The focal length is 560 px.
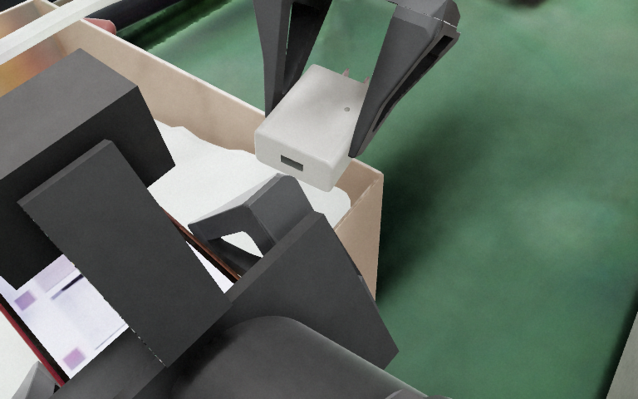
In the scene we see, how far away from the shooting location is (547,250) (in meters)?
0.535

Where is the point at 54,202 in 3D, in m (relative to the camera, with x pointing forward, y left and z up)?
(0.104, 0.049, -0.001)

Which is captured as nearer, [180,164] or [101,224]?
[101,224]

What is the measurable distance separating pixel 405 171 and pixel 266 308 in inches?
17.94

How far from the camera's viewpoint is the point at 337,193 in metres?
0.364

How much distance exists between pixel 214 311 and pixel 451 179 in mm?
487

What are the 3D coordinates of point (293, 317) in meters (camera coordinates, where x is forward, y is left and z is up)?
(0.165, 0.007, -0.034)

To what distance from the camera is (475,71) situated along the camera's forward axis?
676mm

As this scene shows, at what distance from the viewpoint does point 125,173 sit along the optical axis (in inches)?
4.39

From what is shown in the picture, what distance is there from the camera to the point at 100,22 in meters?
0.437

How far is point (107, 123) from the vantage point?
0.364 ft

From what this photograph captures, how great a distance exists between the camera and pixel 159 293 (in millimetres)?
121

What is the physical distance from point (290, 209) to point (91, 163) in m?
0.093

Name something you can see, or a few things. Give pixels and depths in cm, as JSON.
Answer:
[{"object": "white cable", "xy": [12, 43], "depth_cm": 21.9}, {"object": "white charger plug", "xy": [298, 120], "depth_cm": 27.7}]

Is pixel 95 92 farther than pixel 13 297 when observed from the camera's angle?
No

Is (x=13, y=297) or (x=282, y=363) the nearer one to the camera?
(x=282, y=363)

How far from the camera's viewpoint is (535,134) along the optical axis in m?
0.616

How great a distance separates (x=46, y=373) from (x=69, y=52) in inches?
12.28
